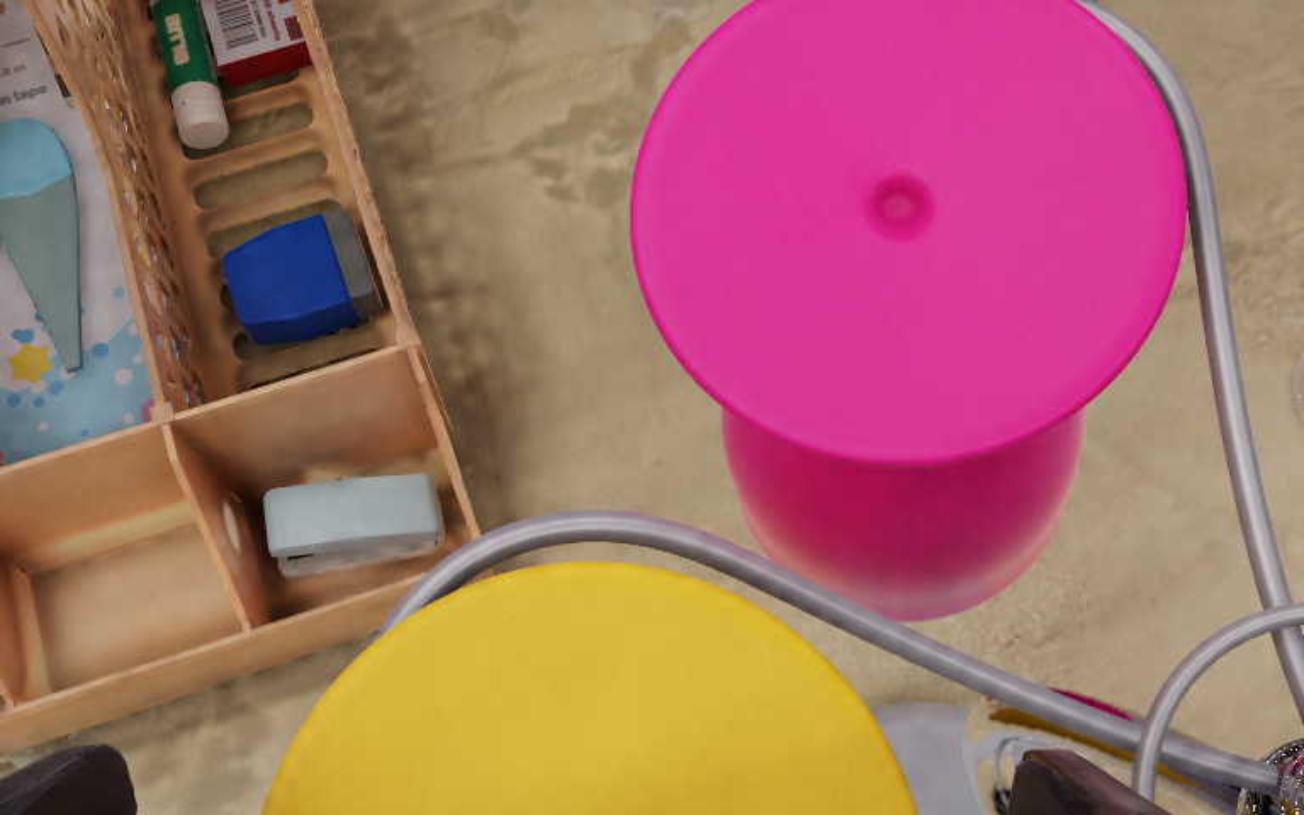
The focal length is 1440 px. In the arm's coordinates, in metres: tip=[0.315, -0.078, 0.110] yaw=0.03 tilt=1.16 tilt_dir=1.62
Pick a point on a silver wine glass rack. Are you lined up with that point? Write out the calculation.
Silver wine glass rack: pixel (1021, 719)
Spot straight below the gripper: (577, 763)
Gap right in the image ≈ 0.071 m
Gap up in the image ≈ 0.020 m
Image right, in the arm's axes = (cos(yaw), sin(yaw)) = (cos(0.03), sin(0.03)) = (1.000, 0.030)
Image up, in the arm's axes = (-sin(yaw), cos(yaw)) = (-0.030, 1.000)
Move = gap right × image right + gap up × image up = 0.071 × (1.000, 0.030) + 0.020 × (-0.030, 1.000) = (0.070, 0.022) m
Goal = tip + move = (0.315, -0.078) + (0.070, 0.022) = (0.385, -0.056) m
Distance to move = √(0.070² + 0.022²) = 0.073 m
Lined up (within 0.02 m)? 0.073 ≥ 0.02, so no
